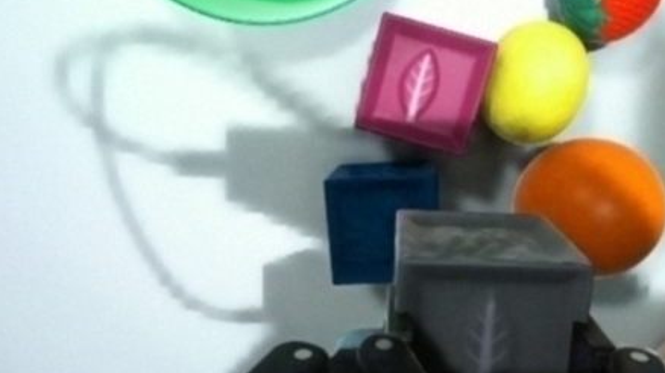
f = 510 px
the pink cube located at (439, 81)-point (5, 105) closer to camera = the pink cube located at (439, 81)
distance camera to the yellow toy lemon located at (532, 108) = 9.0 inches
the small red fruit located at (612, 5) depth estimate = 8.9 inches
line length the pink cube located at (439, 81) to the small red fruit located at (612, 5) = 3.4 inches
point (419, 203) distance from lens = 9.7 inches
sensor-to-point (518, 175) distance = 11.2 inches
point (471, 140) z-depth = 11.3 inches
